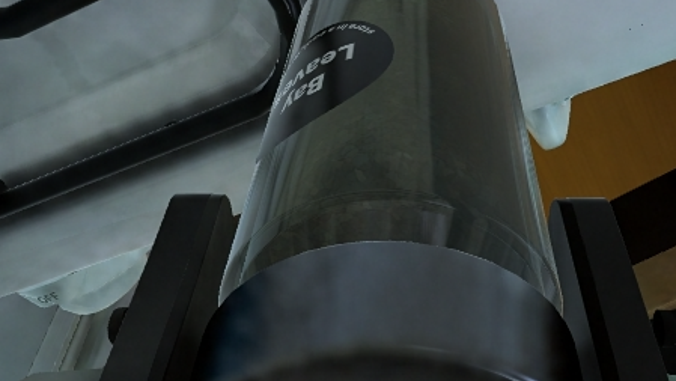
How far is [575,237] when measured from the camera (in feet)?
0.282

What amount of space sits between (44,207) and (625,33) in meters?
0.178

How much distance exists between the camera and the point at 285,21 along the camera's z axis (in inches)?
7.29

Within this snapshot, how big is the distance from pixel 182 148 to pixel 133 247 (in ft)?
0.150

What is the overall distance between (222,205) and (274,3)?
99mm

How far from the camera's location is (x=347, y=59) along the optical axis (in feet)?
0.347

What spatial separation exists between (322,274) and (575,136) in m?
1.376

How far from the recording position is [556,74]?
192 mm

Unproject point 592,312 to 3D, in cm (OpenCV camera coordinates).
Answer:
(2.7, 1.3, 7.8)

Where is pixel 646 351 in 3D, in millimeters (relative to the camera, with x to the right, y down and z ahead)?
(31, 16, 73)

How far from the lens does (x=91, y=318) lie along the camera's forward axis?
0.509 meters

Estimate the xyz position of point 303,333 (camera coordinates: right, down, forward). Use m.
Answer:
(-0.003, 0.013, 0.067)

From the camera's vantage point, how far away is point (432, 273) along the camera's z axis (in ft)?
0.232

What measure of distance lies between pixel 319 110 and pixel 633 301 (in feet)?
0.148

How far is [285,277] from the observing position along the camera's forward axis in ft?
0.243

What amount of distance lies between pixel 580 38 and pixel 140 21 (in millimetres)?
124

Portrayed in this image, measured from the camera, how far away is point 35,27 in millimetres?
161

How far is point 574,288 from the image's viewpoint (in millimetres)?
83
